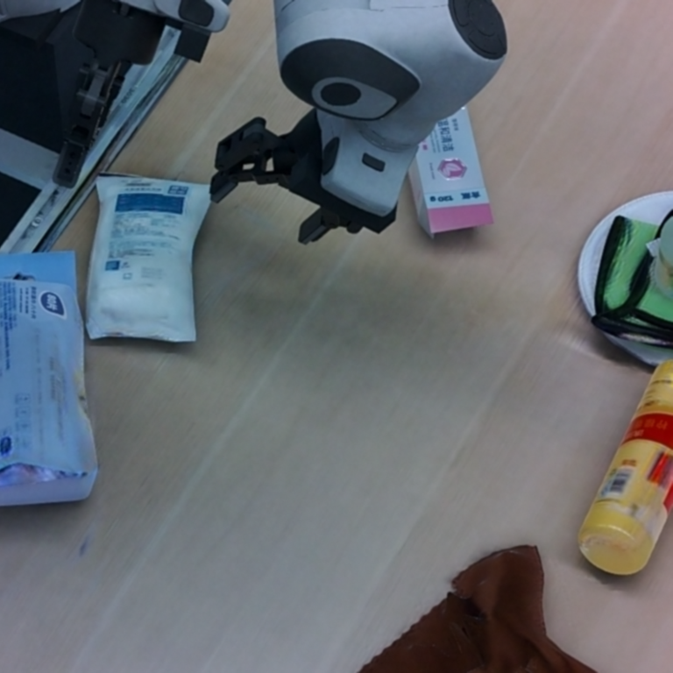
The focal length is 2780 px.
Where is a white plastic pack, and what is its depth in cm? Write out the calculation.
Pixel: (153, 291)
Opposite edges: (91, 254), (190, 263)
Span in the image = √((190 − 91)² + (263 − 254)²) = 99 px
Physical span ≈ 9.2 cm
Distance = focal length × physical span ÷ span in the image = 2780 × 9.2 ÷ 99 = 258.3 cm
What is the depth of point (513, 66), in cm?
267.3
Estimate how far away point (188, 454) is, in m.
2.418
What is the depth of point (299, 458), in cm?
241.3
